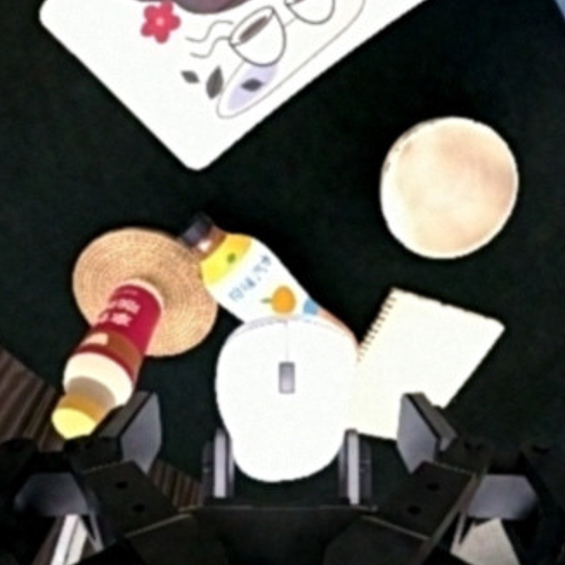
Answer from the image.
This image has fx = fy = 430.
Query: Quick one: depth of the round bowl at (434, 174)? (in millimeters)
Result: 356
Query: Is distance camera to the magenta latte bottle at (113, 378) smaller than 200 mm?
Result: No.
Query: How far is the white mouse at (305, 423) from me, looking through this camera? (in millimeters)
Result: 178
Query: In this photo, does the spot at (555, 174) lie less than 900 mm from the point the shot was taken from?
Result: Yes.
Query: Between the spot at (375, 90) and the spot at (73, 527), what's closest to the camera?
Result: spot at (375, 90)
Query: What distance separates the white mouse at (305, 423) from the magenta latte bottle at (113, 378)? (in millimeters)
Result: 183
